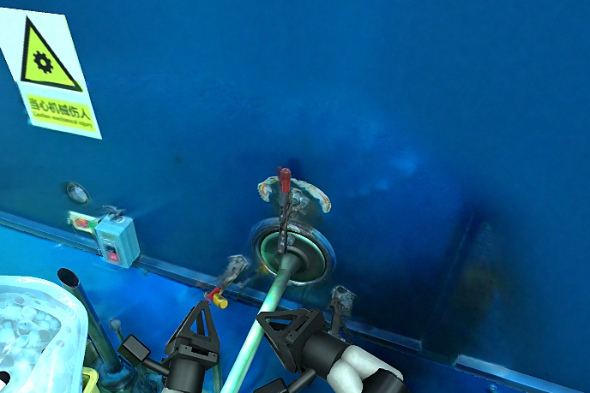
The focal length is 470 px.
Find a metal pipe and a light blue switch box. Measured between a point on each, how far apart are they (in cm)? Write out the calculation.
Metal pipe: at (303, 251), depth ≈ 76.4 cm
Light blue switch box: at (123, 245), depth ≈ 91.5 cm
Offset across the image ≈ 33.0 cm
Depth offset = 91.5 - 76.4 = 15.1 cm
Total distance = √(offset across the image² + depth offset²) = √(33.0² + 15.1²) = 36.3 cm
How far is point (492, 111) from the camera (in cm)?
51.8
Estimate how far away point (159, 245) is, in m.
0.949
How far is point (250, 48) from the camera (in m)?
0.583
